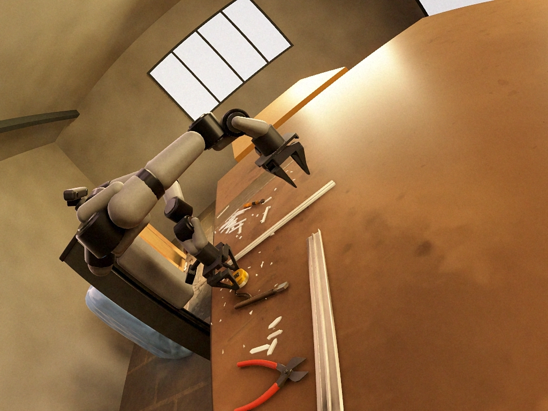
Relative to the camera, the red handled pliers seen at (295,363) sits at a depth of 0.389 metres.
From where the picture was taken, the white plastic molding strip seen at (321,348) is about 0.387 metres away.
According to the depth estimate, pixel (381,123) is 0.816 metres from the camera.
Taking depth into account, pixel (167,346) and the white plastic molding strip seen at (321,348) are 1.954 metres apart.
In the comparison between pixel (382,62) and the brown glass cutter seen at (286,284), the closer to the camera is the brown glass cutter seen at (286,284).
